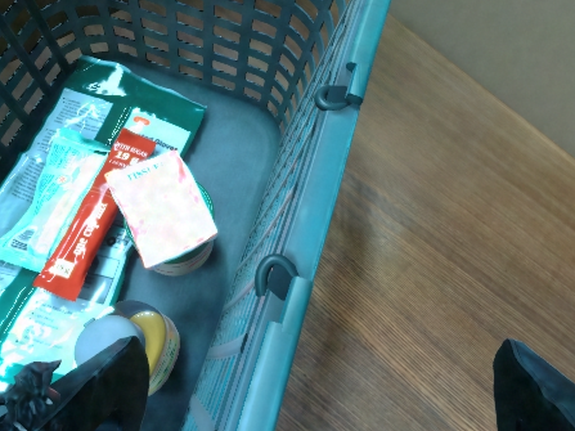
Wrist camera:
The longest visible dimension of the pink tissue pack seen at <149, 202> is 8 centimetres.
The pink tissue pack seen at <149, 202> measures 5 centimetres across.
The 3D distance between the red coffee stick packet seen at <94, 210> and the jar seen at <197, 259> comes to 9 centimetres.
The real-world distance between the pink tissue pack seen at <149, 202> and the grey plastic basket seen at <230, 147> is approximately 16 centimetres.
